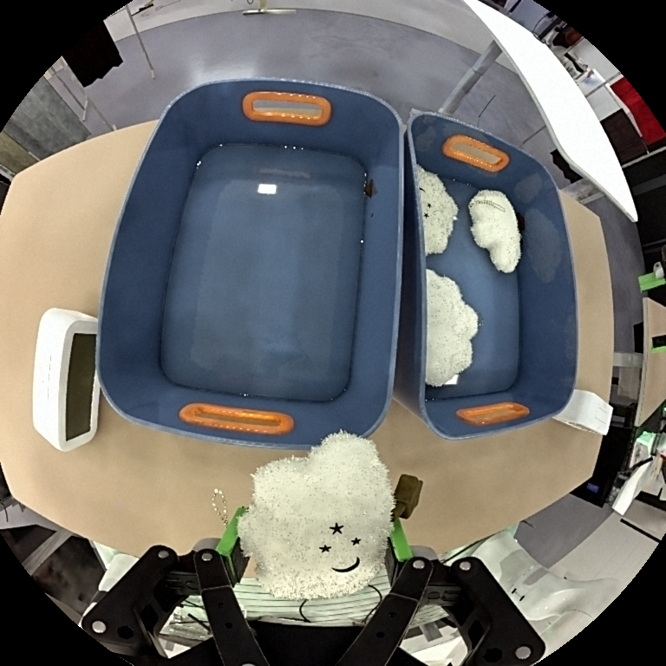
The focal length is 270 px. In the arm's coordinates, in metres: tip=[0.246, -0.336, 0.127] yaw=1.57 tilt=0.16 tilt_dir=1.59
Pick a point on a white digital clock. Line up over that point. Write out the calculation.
White digital clock: pixel (55, 388)
Going straight down, the gripper lands at: (304, 442)
Offset right in the picture ≈ -0.229 m
Offset up in the picture ≈ 0.056 m
Picture right, in the arm's axes = (cos(yaw), sin(yaw)) = (cos(1.57), sin(1.57)) = (0.001, 1.000)
Picture up, in the arm's axes = (-sin(yaw), cos(yaw)) = (-1.000, 0.001)
Move = offset right × picture right + offset up × picture up = -0.229 × (0.001, 1.000) + 0.056 × (-1.000, 0.001) = (-0.056, -0.229) m
New position = tip + move = (0.246, -0.336) + (-0.056, -0.229) = (0.190, -0.565) m
Length of the move = √((-0.056)² + (-0.229)²) = 0.236 m
Lined up already (within 0.02 m)? 0.236 ≥ 0.02, so no
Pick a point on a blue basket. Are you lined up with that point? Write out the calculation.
Blue basket: pixel (277, 306)
Going straight down, the gripper lands at: (304, 442)
Offset right in the picture ≈ -0.023 m
Offset up in the picture ≈ 0.129 m
Picture right, in the arm's axes = (cos(yaw), sin(yaw)) = (cos(1.57), sin(1.57)) = (0.001, 1.000)
Picture up, in the arm's axes = (-sin(yaw), cos(yaw)) = (-1.000, 0.001)
Move = offset right × picture right + offset up × picture up = -0.023 × (0.001, 1.000) + 0.129 × (-1.000, 0.001) = (-0.129, -0.023) m
New position = tip + move = (0.246, -0.336) + (-0.129, -0.023) = (0.117, -0.359) m
Length of the move = √((-0.129)² + (-0.023)²) = 0.131 m
Lined up (within 0.02 m)? 0.131 ≥ 0.02, so no
